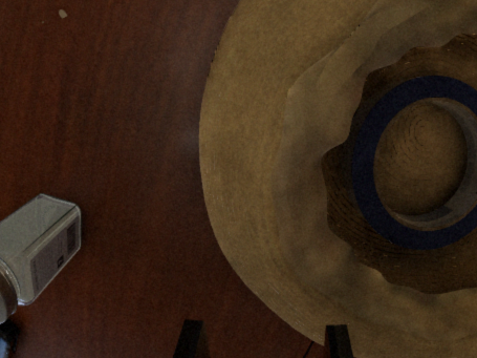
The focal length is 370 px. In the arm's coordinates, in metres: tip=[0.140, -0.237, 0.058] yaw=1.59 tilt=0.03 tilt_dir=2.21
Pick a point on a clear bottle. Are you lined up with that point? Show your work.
Clear bottle: pixel (37, 224)
Going straight down, the gripper lands at: (269, 268)
Offset right in the image ≈ -0.156 m
Offset up in the image ≈ -0.004 m
Image right, in the arm's axes = (cos(yaw), sin(yaw)) = (cos(1.59), sin(1.59)) = (-0.019, 1.000)
Image up, in the arm's axes = (-sin(yaw), cos(yaw)) = (-1.000, -0.019)
Move = offset right * image right + offset up * image up = -0.156 * (-0.019, 1.000) + (-0.004) * (-1.000, -0.019) = (0.007, -0.156) m
Target = tip + move = (0.140, -0.237) + (0.007, -0.156) = (0.147, -0.393) m
Distance to move = sqrt(0.007^2 + (-0.156)^2) = 0.156 m
Lined up (within 0.02 m)? 0.156 >= 0.02, so no
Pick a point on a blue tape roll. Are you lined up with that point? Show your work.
Blue tape roll: pixel (362, 160)
Going straight down, the gripper lands at: (269, 268)
Offset right in the image ≈ 0.052 m
Offset up in the image ≈ 0.038 m
Image right, in the arm's axes = (cos(yaw), sin(yaw)) = (cos(1.59), sin(1.59)) = (-0.019, 1.000)
Image up, in the arm's axes = (-sin(yaw), cos(yaw)) = (-1.000, -0.019)
Move = offset right * image right + offset up * image up = 0.052 * (-0.019, 1.000) + 0.038 * (-1.000, -0.019) = (-0.039, 0.051) m
Target = tip + move = (0.140, -0.237) + (-0.039, 0.051) = (0.101, -0.186) m
Distance to move = sqrt((-0.039)^2 + 0.051^2) = 0.064 m
Lined up (within 0.02 m)? 0.064 >= 0.02, so no
